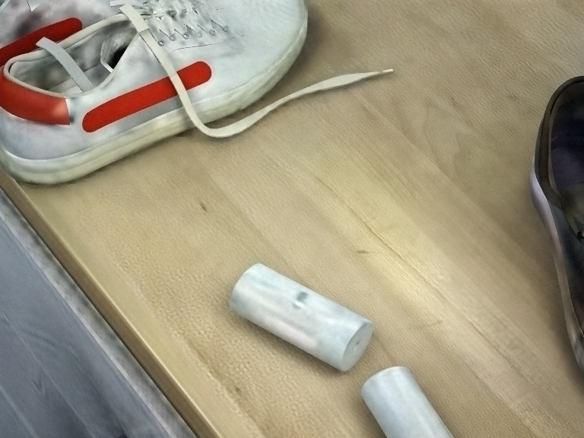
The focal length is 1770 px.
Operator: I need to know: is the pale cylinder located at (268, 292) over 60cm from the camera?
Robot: Yes.
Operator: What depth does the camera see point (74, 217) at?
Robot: Roughly 112.2cm.
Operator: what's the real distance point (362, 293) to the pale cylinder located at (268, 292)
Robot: Roughly 7.0cm.
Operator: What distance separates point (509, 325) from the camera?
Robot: Roughly 106.5cm.
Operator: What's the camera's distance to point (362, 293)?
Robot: Roughly 108.1cm.
